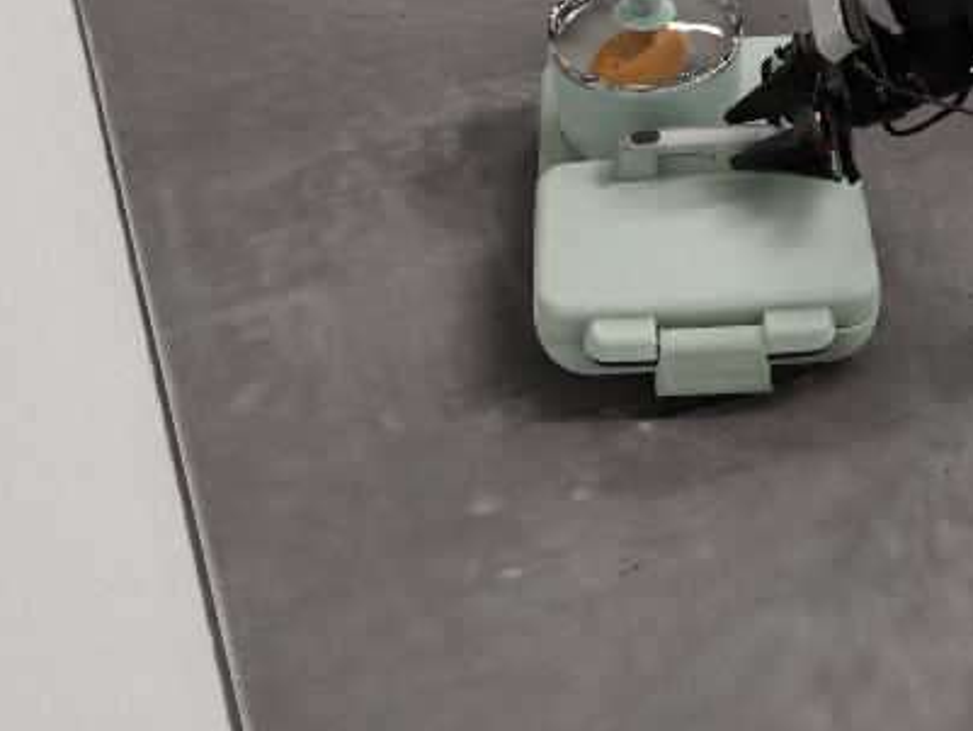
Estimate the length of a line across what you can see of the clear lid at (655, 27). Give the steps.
True span ≈ 15.5 cm
Opposite edges: (548, 27), (742, 27)
Span in pixels = 742 - 548 = 194 px
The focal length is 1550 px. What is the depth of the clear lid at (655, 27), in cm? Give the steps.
Depth = focal length · true span / span in pixels = 1550 · 15.5 / 194 = 123.8 cm
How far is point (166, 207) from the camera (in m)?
1.324
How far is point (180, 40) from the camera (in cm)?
147.7
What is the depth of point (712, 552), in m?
1.084
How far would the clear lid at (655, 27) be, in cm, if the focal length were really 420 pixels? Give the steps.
Depth = focal length · true span / span in pixels = 420 · 15.5 / 194 = 33.6 cm
